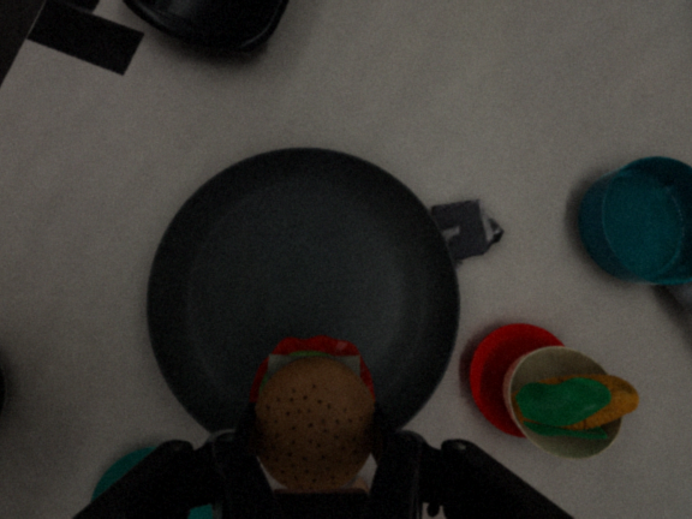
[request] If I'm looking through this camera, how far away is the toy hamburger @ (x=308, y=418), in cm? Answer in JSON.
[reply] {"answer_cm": 13.4}
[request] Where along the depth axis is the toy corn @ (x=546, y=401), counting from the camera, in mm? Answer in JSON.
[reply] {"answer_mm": 241}
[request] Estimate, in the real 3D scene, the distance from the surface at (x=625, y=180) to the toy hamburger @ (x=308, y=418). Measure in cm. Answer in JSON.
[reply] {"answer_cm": 37.3}
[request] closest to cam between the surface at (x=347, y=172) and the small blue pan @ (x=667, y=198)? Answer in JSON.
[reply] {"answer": "surface at (x=347, y=172)"}
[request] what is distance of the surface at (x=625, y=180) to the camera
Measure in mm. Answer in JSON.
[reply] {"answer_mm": 323}
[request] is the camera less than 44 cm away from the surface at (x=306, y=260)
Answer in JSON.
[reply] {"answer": true}
